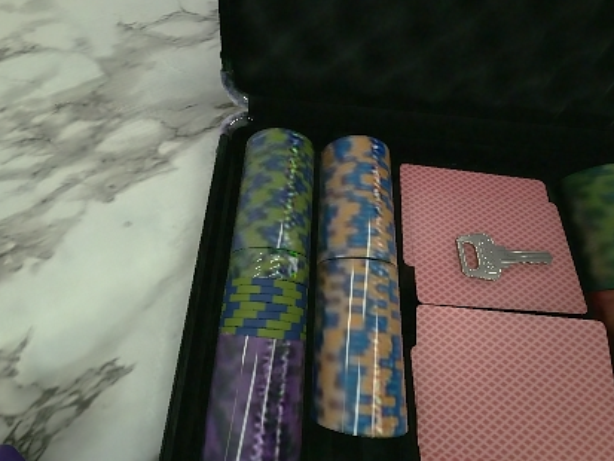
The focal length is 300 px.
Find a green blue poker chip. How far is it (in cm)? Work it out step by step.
Location: (237, 304)
Edge pixels: (223, 304), (306, 311)
Span in pixels = sqrt((306 - 223)^2 + (311 - 304)^2) = 83 px
Actual span ≈ 3.6 cm
Depth = focal length * actual span / span in pixels = 300 * 3.6 / 83 = 13.0 cm
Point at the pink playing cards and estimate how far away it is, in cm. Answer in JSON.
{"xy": [559, 369], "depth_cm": 13.8}
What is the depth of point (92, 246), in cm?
17.6
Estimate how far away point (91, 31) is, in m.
0.240
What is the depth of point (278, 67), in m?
0.162
